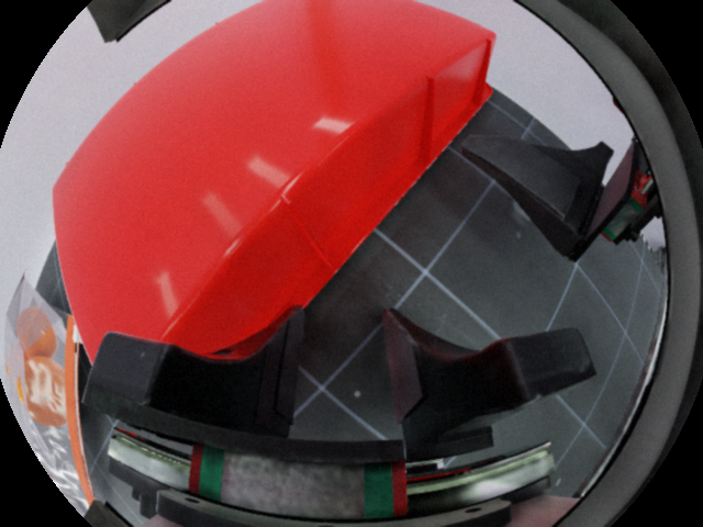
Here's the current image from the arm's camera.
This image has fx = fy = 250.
Operator: Find the distance between the spot at pixel (539, 284) and the clear bag at (71, 328).
Robot: Close to 40.7 centimeters.
Operator: So how far away from us is the clear bag at (71, 328) in this picture?
Robot: Roughly 12.4 centimeters from the viewpoint.
Operator: How far is the spot at pixel (193, 42) away from the spot at pixel (324, 63)?
Robot: approx 18.0 centimeters
Operator: If I'm looking through this camera, how far away is the spot at pixel (237, 300)?
Robot: The camera is 11.5 centimeters from the spot at pixel (237, 300).
Operator: Of the two, the spot at pixel (266, 14) and the spot at pixel (100, 338), which one is farther back?
Robot: Looks like the spot at pixel (266, 14).
Operator: Which is closer: the spot at pixel (539, 284), the spot at pixel (324, 63)?
Robot: The spot at pixel (324, 63) is closest.
Operator: How far back from the lens is the spot at pixel (193, 42)?
Robot: Somewhere near 15.4 centimeters.
